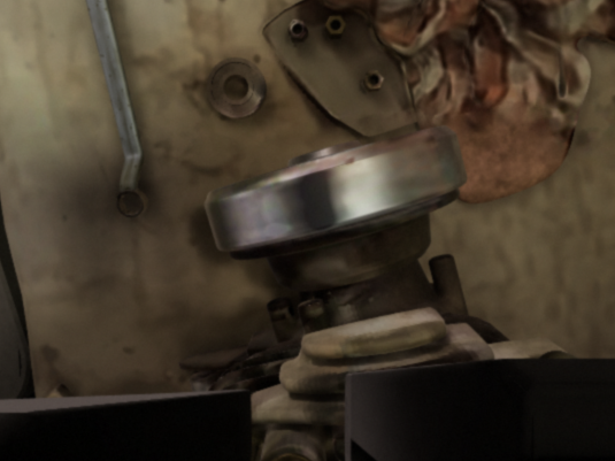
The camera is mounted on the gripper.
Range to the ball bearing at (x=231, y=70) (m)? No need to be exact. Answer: 0.32 m.
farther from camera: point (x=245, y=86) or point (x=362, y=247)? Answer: Point (x=245, y=86).
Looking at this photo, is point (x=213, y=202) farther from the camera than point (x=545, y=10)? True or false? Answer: False.
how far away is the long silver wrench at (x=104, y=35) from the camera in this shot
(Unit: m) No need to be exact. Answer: 0.32 m.
